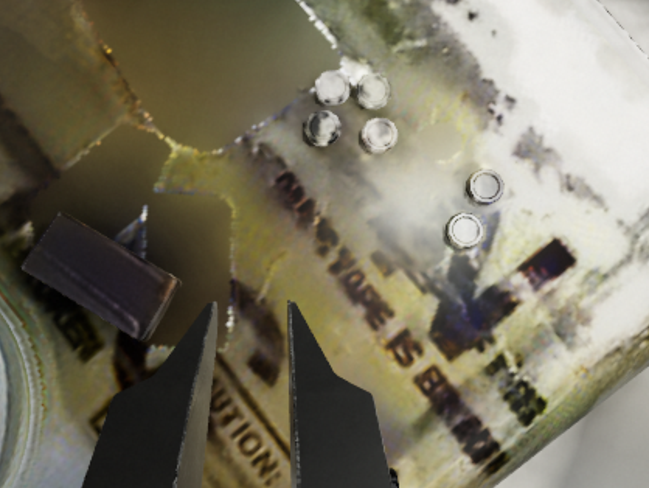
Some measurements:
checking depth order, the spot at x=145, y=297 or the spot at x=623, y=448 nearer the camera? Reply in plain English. The spot at x=145, y=297, I think.
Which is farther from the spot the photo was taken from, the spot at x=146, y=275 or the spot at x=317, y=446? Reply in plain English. I think the spot at x=146, y=275.
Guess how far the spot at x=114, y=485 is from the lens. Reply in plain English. Around 63 mm.
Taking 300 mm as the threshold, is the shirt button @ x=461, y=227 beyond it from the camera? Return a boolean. False
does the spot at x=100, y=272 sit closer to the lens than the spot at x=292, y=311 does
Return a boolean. False
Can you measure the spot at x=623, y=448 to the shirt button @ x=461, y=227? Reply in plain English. About 135 mm apart.
